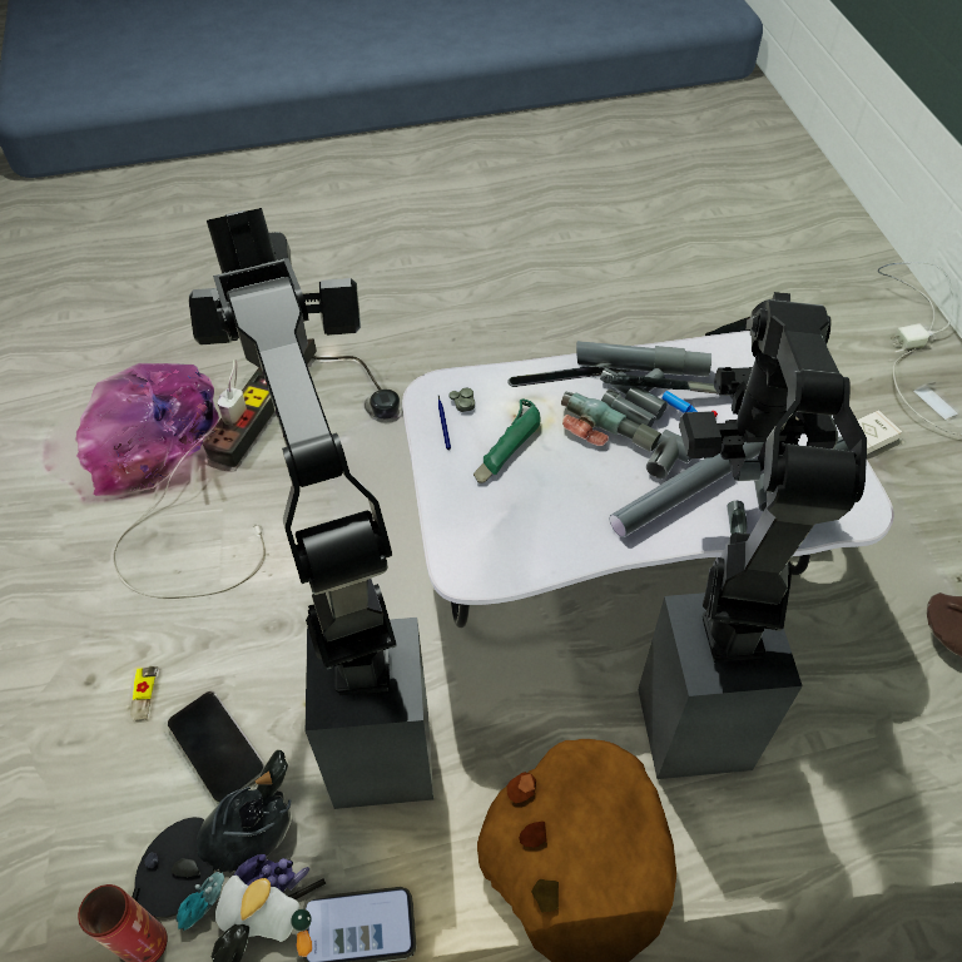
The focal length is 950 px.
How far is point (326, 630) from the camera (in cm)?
104.2
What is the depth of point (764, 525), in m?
0.972
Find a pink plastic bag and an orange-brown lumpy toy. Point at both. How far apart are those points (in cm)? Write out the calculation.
Pink plastic bag: at (124, 406), depth ≈ 166.1 cm
Orange-brown lumpy toy: at (566, 881), depth ≈ 119.2 cm
Offset in the image plane ≈ 96.4 cm
Depth offset = 166.1 − 119.2 = 46.9 cm
Total distance = √(offset in the image plane² + depth offset²) = √(96.4² + 46.9²) = 107.2 cm
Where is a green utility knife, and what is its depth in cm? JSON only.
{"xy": [531, 424], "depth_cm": 138.5}
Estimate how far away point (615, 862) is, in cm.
120.2
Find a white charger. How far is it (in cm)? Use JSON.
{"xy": [907, 341], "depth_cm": 187.7}
